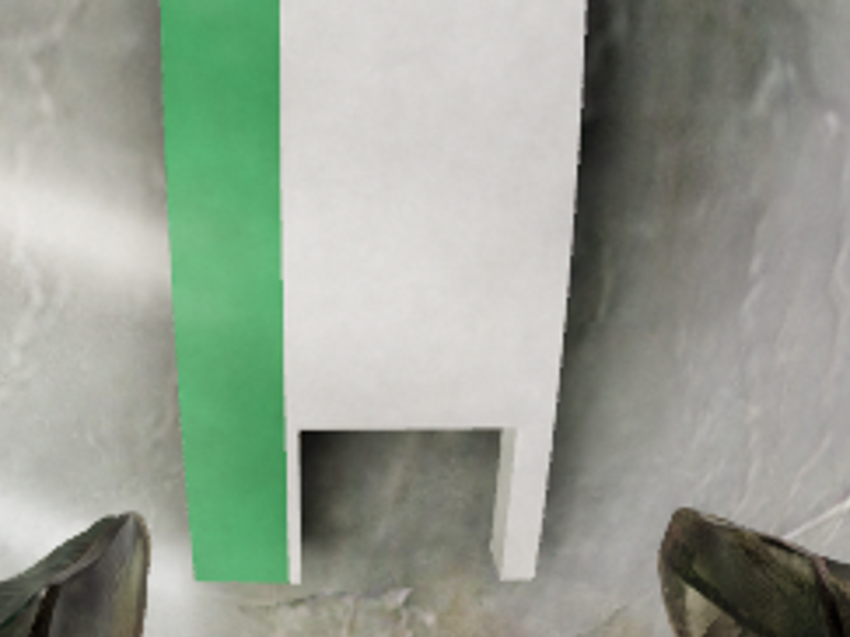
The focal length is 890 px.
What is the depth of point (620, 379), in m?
0.17
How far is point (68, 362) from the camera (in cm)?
16.8
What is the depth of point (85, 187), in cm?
15.4
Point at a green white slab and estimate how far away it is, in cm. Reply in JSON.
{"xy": [372, 138], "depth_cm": 14.0}
